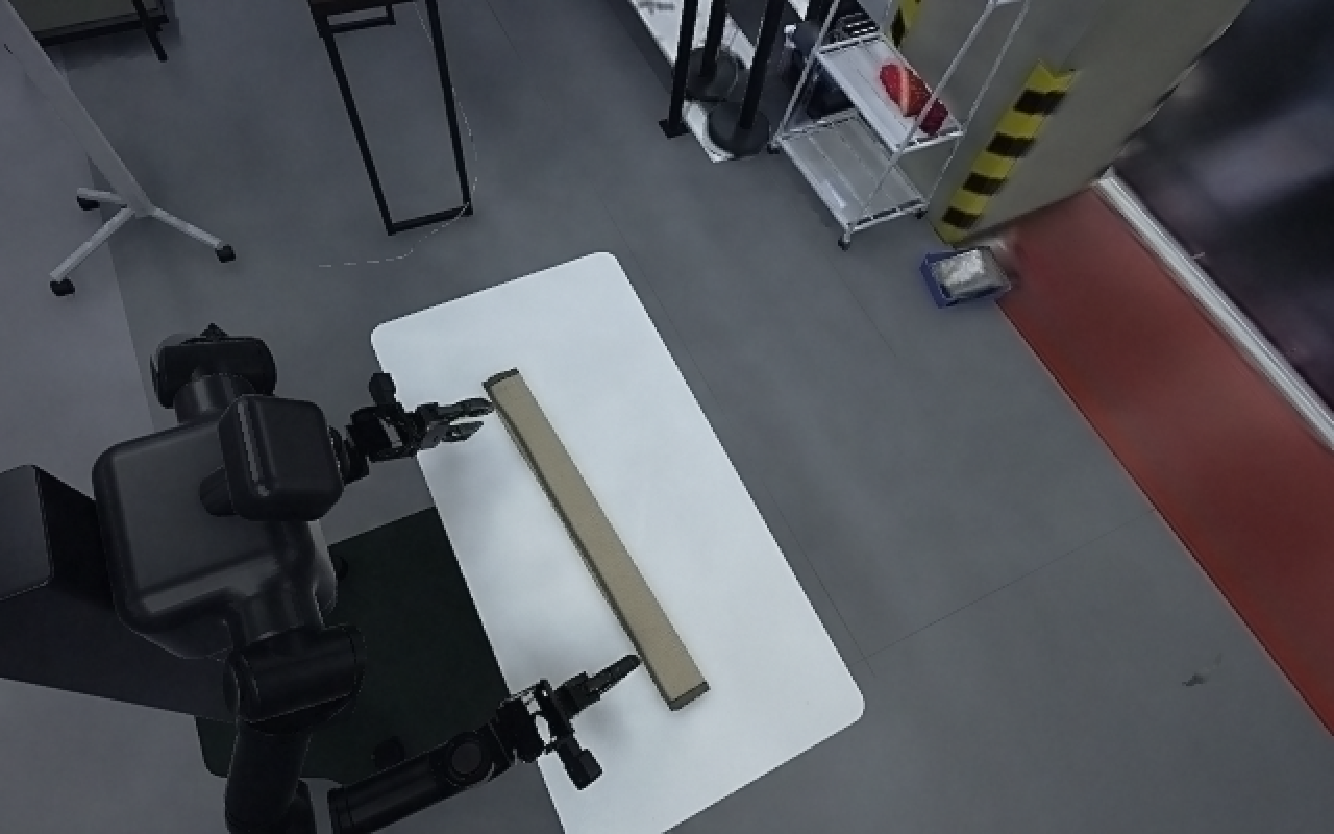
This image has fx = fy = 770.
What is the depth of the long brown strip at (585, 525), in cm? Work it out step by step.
Actual size: about 78.9 cm
Edges: (495, 375), (691, 702)
Size in the image = sqrt((691 - 495)^2 + (702 - 375)^2) = 381 px
Depth = focal length * actual size / size in the image = 770 * 78.9 / 381 = 159.5 cm
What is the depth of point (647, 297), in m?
2.800
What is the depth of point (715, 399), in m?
2.640
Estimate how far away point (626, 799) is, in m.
1.360
